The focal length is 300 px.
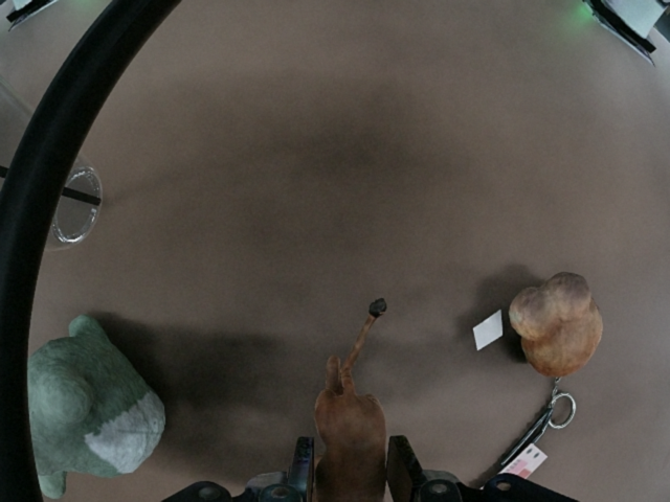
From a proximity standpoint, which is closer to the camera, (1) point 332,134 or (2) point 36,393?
(2) point 36,393

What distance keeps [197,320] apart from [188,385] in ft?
0.133

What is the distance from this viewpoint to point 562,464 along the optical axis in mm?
148

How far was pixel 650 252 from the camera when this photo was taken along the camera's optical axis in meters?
0.178

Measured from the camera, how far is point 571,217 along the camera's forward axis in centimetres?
17.5

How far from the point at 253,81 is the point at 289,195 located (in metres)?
0.091

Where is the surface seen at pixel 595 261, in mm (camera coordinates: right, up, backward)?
(204, -9, -172)

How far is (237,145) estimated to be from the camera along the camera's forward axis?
170 millimetres

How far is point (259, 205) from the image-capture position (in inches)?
6.52

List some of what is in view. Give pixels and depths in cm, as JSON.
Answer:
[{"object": "lion statue", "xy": [350, 472], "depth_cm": 8.2}, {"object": "keychain", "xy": [549, 314], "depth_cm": 12.1}]

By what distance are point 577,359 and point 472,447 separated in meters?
0.087

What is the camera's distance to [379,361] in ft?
0.514

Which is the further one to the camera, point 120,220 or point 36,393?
point 120,220

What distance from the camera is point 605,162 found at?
0.611 ft

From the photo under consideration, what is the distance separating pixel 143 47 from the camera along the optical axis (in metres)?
0.181

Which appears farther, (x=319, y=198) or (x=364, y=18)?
(x=364, y=18)

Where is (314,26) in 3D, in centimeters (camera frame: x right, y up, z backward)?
(-1.6, 17.6, -18.8)

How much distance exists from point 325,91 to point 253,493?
0.212 meters
